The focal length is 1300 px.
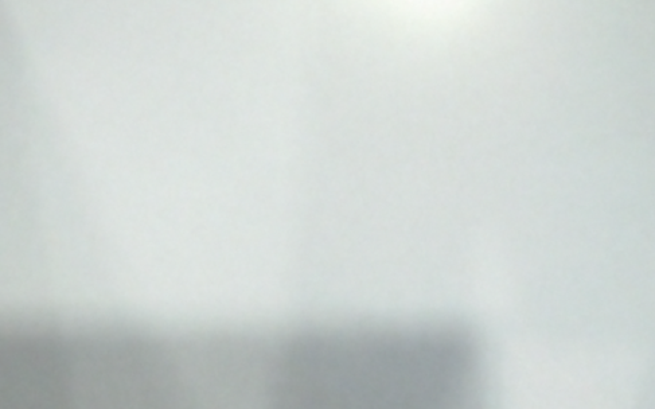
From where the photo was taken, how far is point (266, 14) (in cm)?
16.2

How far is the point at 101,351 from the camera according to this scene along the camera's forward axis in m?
0.162

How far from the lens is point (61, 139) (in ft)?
0.530

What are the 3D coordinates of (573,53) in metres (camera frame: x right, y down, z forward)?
(0.031, -0.019, 0.164)

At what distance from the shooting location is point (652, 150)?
0.539 ft

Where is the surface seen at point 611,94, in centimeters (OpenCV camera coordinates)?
(3.5, -1.4, 16.4)

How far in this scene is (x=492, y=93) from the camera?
0.163 meters

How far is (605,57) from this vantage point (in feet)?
0.537

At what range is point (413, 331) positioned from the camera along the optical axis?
6.45 inches

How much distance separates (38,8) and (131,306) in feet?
0.126

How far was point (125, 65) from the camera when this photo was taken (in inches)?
6.35

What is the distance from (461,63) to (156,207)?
0.042 m

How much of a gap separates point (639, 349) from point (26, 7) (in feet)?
0.288

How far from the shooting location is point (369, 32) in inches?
6.40

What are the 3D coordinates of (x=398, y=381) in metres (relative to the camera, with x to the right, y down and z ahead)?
(0.009, 0.022, 0.164)

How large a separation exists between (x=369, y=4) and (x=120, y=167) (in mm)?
37

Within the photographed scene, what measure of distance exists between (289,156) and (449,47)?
2.4cm
